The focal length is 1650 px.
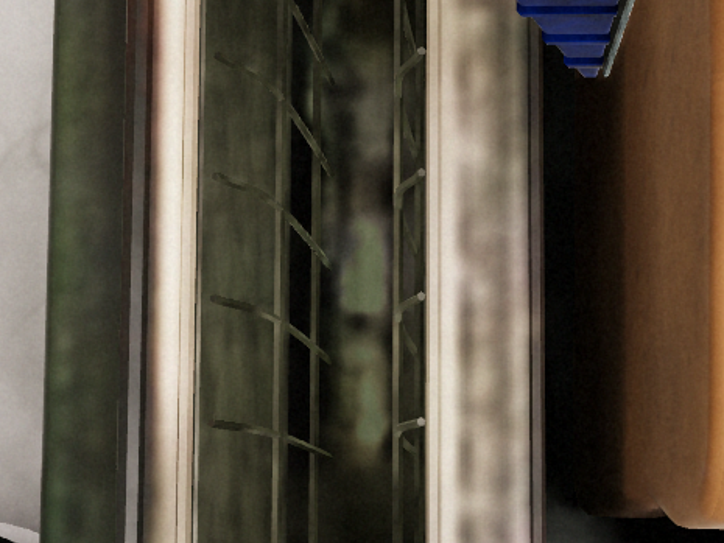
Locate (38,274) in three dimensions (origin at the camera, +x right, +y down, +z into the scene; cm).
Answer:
(-8.8, 0.1, 45.2)

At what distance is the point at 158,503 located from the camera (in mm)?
243

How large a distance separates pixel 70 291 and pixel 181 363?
0.021 m

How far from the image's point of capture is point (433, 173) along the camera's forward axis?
0.245m

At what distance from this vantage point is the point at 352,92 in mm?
340

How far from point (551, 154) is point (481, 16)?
0.285 ft

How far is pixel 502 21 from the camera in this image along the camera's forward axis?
0.818ft

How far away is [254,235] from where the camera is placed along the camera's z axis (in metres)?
0.298

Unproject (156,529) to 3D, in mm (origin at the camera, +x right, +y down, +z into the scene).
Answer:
(-30, 38, 242)

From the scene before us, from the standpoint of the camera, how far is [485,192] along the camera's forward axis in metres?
0.245

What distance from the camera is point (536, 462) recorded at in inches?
9.29

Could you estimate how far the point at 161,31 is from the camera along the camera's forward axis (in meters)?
0.255

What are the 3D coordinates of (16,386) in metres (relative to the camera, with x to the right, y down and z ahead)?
(-0.093, 0.031, 0.447)

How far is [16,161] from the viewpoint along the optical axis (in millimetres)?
458
